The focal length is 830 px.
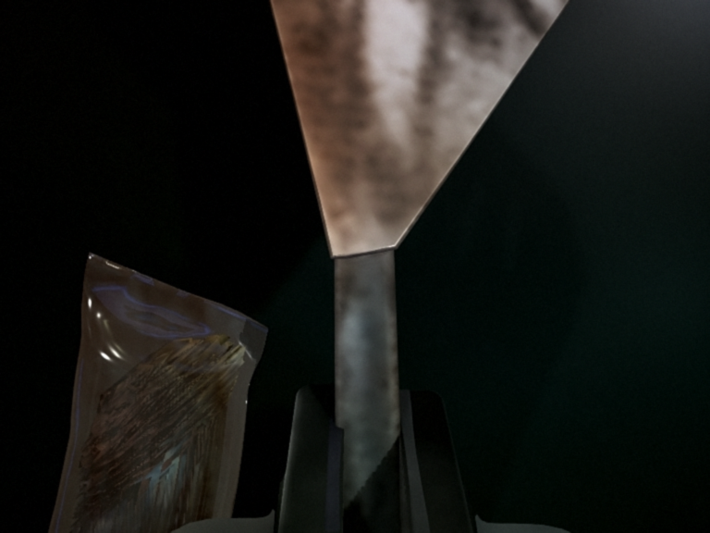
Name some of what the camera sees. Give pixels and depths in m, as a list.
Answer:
- wrapped snack bar (141,440): 0.173 m

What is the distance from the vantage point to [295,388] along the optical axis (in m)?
0.19

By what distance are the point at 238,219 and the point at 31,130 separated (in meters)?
0.05

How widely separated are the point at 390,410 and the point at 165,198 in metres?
0.10

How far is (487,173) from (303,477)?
107 mm

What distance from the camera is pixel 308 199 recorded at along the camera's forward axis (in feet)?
0.60

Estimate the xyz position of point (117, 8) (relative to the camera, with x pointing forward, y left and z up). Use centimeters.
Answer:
(18.0, 5.2, 5.6)

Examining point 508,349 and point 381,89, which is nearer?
point 381,89

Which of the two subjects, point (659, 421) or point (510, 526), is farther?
point (659, 421)

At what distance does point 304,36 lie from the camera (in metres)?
0.10

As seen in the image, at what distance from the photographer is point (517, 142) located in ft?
0.58

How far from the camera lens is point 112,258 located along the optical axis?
0.19m

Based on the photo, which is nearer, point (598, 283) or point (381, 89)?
point (381, 89)

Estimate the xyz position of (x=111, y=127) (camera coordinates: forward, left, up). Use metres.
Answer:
(0.184, 0.054, 0.031)

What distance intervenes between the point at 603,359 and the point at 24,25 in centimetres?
14.8

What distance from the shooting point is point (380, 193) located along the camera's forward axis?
0.308ft

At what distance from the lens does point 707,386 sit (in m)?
0.18

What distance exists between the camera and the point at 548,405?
0.611 feet
